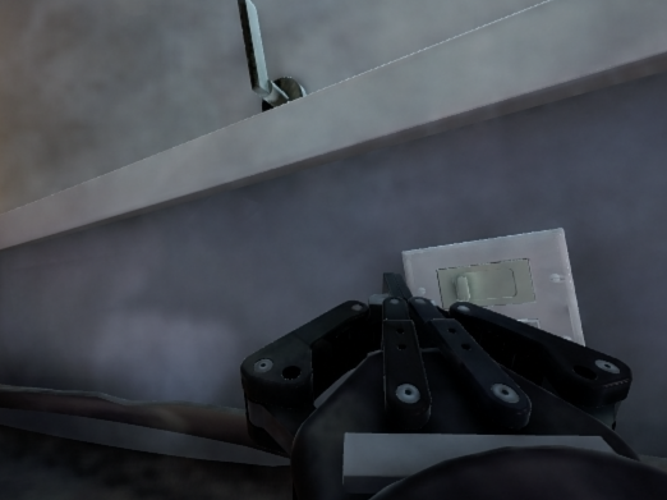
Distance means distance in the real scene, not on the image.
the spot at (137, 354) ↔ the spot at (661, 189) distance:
55.9 cm.
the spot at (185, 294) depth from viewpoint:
33.3 cm.
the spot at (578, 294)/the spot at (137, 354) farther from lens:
The spot at (137, 354).
